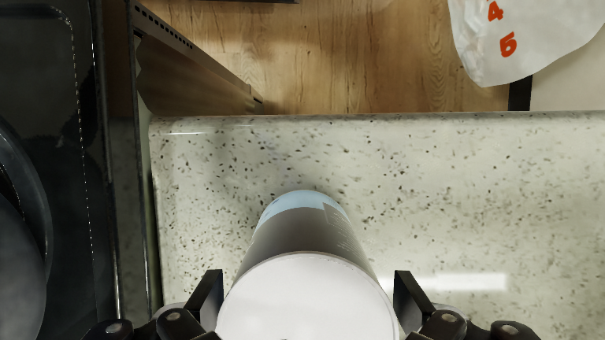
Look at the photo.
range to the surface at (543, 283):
291 mm
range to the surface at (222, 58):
1098 mm
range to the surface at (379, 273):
290 mm
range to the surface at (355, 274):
146 mm
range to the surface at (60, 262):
238 mm
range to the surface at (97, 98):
213 mm
